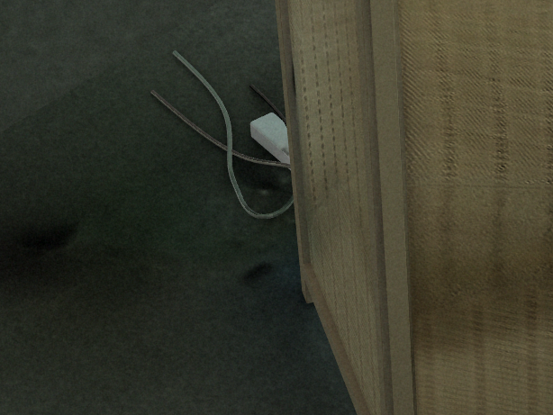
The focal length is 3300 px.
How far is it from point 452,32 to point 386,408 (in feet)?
2.157

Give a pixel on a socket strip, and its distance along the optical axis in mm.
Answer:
(267, 124), 5001 mm

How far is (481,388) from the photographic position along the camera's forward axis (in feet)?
13.668

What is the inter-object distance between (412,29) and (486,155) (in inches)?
7.71

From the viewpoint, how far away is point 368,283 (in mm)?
4232

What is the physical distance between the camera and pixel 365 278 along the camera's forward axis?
4.252 m

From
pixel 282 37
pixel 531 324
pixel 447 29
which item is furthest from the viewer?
pixel 282 37

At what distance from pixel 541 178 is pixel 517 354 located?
30.2 cm

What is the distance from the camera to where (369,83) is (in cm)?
387.2

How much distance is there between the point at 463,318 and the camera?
4091 mm

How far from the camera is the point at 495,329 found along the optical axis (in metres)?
4.084

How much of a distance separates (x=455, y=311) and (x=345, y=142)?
0.262 meters

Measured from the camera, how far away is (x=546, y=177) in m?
3.886

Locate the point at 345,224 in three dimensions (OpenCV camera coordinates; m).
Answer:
(0.090, 0.022, 4.311)

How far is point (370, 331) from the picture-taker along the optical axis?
14.118 ft

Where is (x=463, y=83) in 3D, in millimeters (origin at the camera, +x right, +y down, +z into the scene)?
(217, -144, 3833)

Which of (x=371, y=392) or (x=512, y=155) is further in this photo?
(x=371, y=392)

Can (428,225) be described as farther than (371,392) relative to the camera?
No
